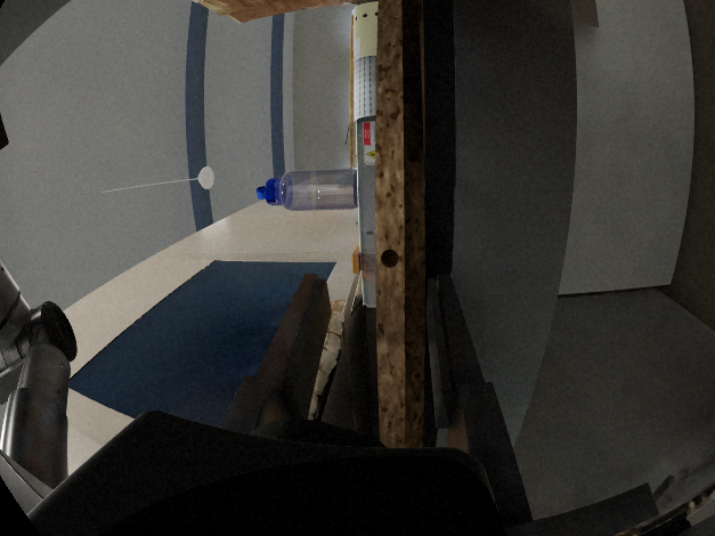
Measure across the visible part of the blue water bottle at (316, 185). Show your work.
True size: about 9.7 cm
Edges: (316, 170), (316, 210)
Apparent size = 210 - 170 = 40 px
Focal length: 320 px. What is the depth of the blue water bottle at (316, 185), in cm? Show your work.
Depth = focal length * true size / apparent size = 320 * 9.7 / 40 = 77.6 cm
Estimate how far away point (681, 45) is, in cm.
58.5
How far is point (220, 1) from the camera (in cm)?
43.3
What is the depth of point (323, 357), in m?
0.581
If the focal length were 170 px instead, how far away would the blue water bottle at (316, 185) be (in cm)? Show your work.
Depth = focal length * true size / apparent size = 170 * 9.7 / 40 = 41.2 cm
